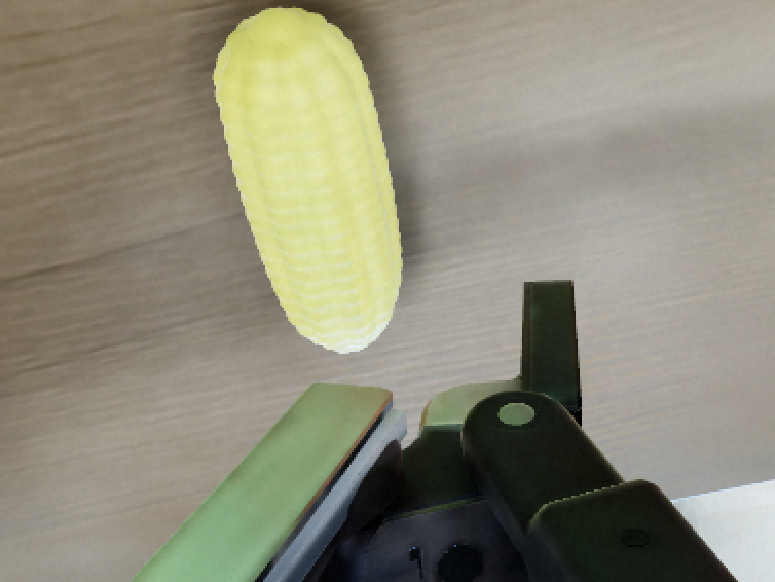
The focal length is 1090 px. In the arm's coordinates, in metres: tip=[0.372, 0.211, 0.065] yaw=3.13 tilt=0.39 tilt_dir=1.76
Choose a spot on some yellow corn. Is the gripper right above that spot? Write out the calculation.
Yellow corn: pixel (280, 147)
Spot straight below the gripper: (639, 14)
Offset right in the image ~ -0.077 m
Offset up in the image ~ -0.006 m
Image right, in the arm's axes = (cos(yaw), sin(yaw)) = (cos(3.13), sin(3.13)) = (-1.000, 0.012)
Image up, in the arm's axes = (-sin(yaw), cos(yaw)) = (-0.012, -1.000)
Move = offset right * image right + offset up * image up = -0.077 * (-1.000, 0.012) + (-0.006) * (-0.012, -1.000) = (0.077, 0.005) m
Target = tip + move = (0.372, 0.211) + (0.077, 0.005) = (0.449, 0.216) m
Distance to move = sqrt(0.077**2 + 0.005**2) = 0.077 m
Lined up (within 0.02 m)? 0.077 >= 0.02, so no
